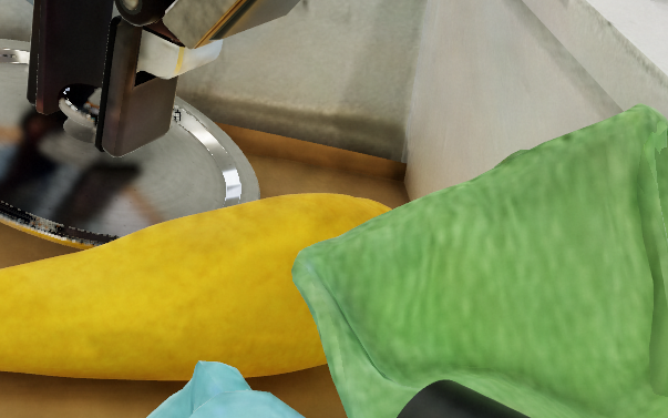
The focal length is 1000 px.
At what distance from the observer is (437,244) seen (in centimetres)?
12.5

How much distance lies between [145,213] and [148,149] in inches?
1.13

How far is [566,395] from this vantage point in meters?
0.124

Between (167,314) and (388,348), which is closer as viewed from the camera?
(388,348)

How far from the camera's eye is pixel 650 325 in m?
0.125

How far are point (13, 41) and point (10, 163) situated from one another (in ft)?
0.217

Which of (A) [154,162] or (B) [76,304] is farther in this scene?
(A) [154,162]

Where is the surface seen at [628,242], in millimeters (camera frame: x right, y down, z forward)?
(37, 4, 127)

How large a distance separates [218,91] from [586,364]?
0.685 ft

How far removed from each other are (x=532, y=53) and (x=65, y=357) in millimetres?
121

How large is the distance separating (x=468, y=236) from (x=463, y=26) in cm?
15.9

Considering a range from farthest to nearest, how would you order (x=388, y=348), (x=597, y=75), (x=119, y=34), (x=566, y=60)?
1. (x=119, y=34)
2. (x=566, y=60)
3. (x=597, y=75)
4. (x=388, y=348)

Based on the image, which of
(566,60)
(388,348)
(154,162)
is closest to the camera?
(388,348)

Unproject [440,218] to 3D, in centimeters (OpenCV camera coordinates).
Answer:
(1.3, 0.1, 12.6)

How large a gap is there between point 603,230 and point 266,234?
0.094 meters

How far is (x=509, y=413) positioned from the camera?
97 mm

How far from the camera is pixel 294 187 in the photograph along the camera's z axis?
0.307m

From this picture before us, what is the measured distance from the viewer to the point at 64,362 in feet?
0.633

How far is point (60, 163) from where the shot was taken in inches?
9.47

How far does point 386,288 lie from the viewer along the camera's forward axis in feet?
0.412

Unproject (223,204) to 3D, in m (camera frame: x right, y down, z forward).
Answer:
(-0.029, -0.001, 0.264)

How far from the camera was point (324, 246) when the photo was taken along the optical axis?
0.422 feet

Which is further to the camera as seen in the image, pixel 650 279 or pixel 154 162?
pixel 154 162
